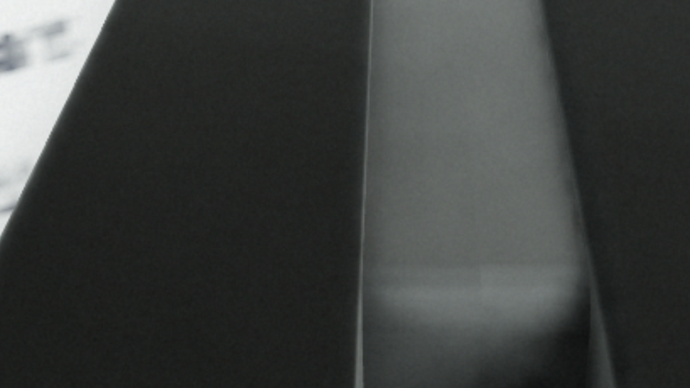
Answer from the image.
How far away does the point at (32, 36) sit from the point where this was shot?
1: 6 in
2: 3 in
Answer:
2
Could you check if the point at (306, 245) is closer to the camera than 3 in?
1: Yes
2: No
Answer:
1
